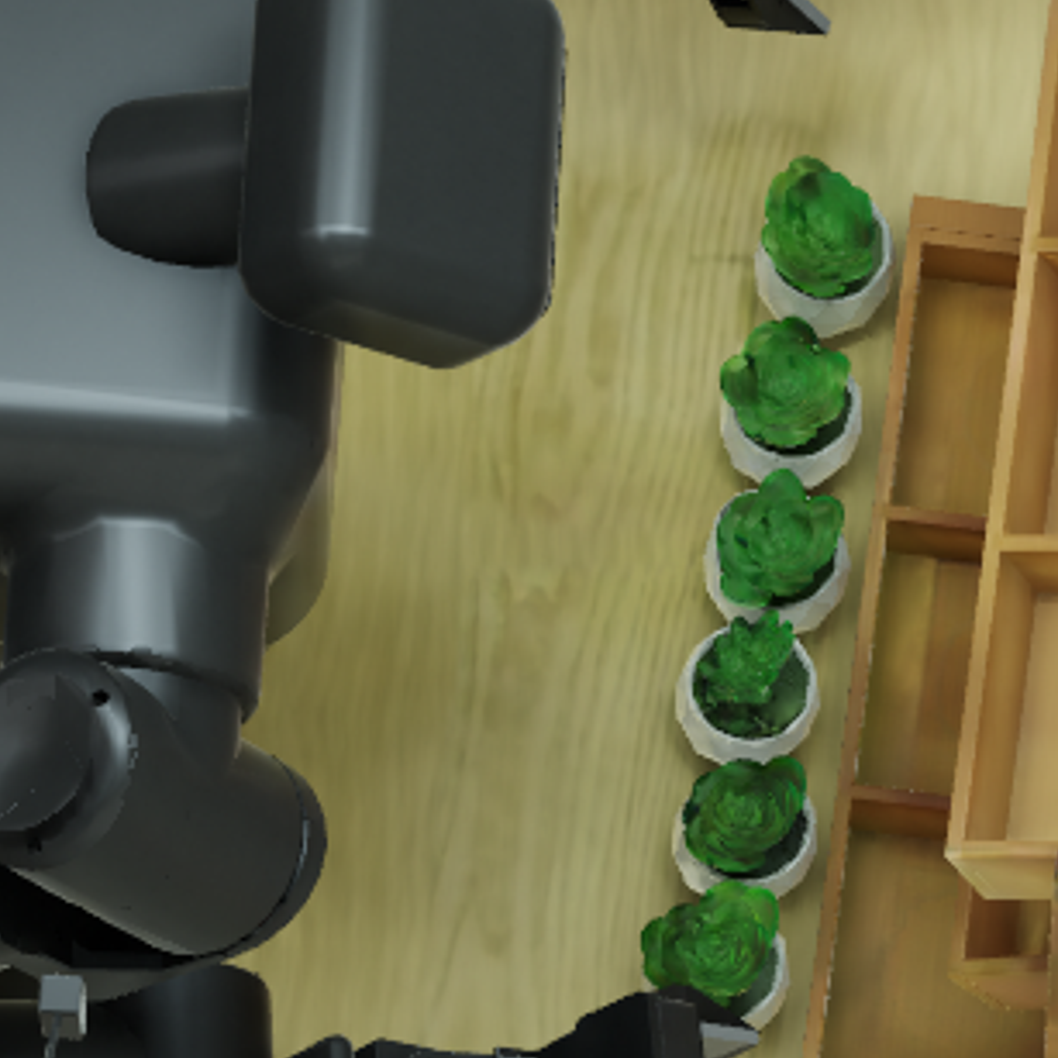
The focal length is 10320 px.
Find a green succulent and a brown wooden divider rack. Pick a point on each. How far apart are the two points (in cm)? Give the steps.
Green succulent: pixel (770, 411), depth ~ 455.3 cm
Brown wooden divider rack: pixel (1032, 666), depth ~ 421.7 cm
Gap in the image plane ~ 16.6 cm
Depth gap = 455.3 - 421.7 = 33.6 cm
Straight-line distance = sqrt(gap in the image plane**2 + depth gap**2) = sqrt(16.6**2 + 33.6**2) = 37.5 cm
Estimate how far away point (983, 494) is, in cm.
459.3
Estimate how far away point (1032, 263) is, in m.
4.221
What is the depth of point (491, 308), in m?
3.860
